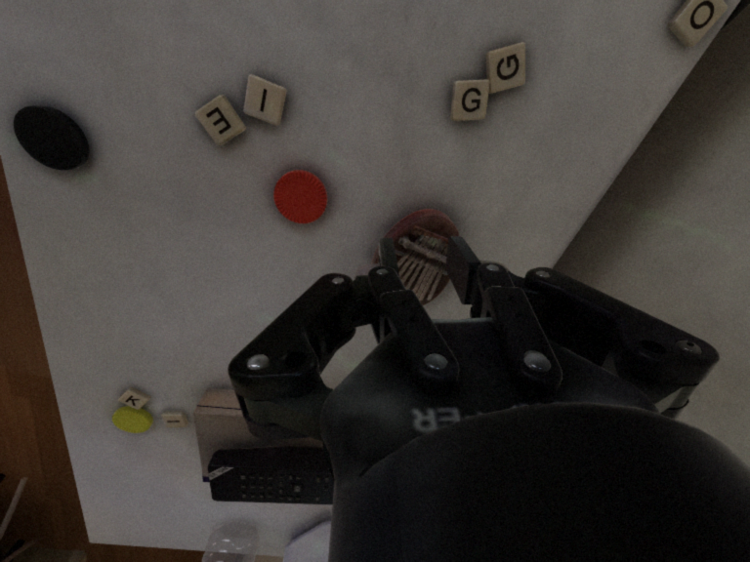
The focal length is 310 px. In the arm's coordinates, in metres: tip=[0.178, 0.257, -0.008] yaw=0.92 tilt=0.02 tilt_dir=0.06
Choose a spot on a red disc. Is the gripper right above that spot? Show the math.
Red disc: pixel (307, 193)
Going straight down, the gripper lands at: (411, 236)
Offset right in the picture ≈ -0.064 m
Offset up in the picture ≈ 0.026 m
Picture right, in the arm's axes = (cos(yaw), sin(yaw)) = (cos(0.92), sin(0.92)) = (0.606, 0.796)
Picture up, in the arm's axes = (-sin(yaw), cos(yaw)) = (-0.796, 0.606)
Move = offset right * picture right + offset up * picture up = -0.064 * (0.606, 0.796) + 0.026 * (-0.796, 0.606) = (-0.059, -0.035) m
New position = tip + move = (0.178, 0.257) + (-0.059, -0.035) = (0.119, 0.222) m
Length of the move = sqrt((-0.059)^2 + (-0.035)^2) = 0.069 m
Lined up (within 0.02 m)? 0.069 >= 0.02, so no
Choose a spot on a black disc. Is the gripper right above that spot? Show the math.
Black disc: pixel (39, 136)
Going straight down, the gripper lands at: (411, 236)
Offset right in the picture ≈ -0.203 m
Offset up in the picture ≈ 0.060 m
Picture right, in the arm's axes = (cos(yaw), sin(yaw)) = (cos(0.92), sin(0.92)) = (0.606, 0.796)
Picture up, in the arm's axes = (-sin(yaw), cos(yaw)) = (-0.796, 0.606)
Move = offset right * picture right + offset up * picture up = -0.203 * (0.606, 0.796) + 0.060 * (-0.796, 0.606) = (-0.171, -0.125) m
New position = tip + move = (0.178, 0.257) + (-0.171, -0.125) = (0.007, 0.132) m
Length of the move = sqrt((-0.171)^2 + (-0.125)^2) = 0.212 m
Lined up (within 0.02 m)? 0.212 >= 0.02, so no
